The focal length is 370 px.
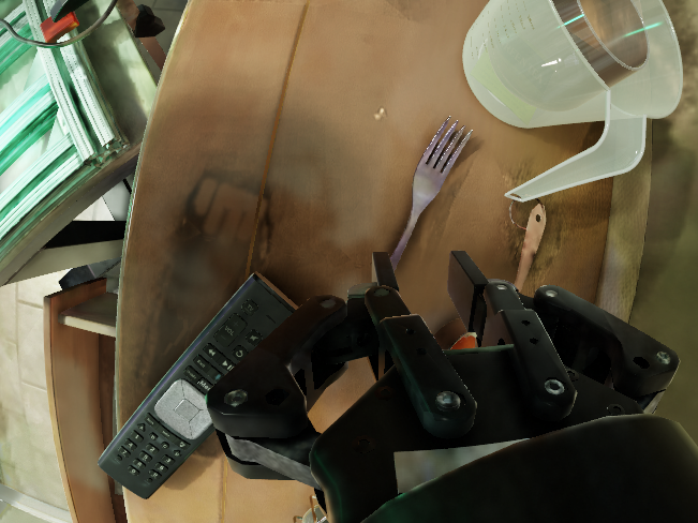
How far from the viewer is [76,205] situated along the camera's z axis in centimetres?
33.3

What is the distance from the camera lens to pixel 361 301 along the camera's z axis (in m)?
0.13

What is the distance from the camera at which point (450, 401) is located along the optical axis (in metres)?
0.07

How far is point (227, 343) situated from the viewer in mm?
205

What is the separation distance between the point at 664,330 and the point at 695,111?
0.19 metres

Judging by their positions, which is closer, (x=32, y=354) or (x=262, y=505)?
(x=262, y=505)

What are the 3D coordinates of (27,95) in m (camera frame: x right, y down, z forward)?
(-0.301, -0.155, 0.228)

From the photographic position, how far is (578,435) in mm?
37

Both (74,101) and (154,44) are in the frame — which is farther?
(154,44)

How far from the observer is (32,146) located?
0.27 metres

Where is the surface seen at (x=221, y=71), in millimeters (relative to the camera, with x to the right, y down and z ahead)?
(-83, -125, 211)

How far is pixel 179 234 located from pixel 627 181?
37.3 centimetres

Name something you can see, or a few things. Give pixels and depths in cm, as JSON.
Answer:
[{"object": "metal fork", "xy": [433, 180], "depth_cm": 24.6}]

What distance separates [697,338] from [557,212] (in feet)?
0.52

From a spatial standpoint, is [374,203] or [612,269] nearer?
[374,203]

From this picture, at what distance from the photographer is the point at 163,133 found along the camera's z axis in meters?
0.21

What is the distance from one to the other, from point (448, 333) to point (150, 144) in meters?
0.24

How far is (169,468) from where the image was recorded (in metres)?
0.20
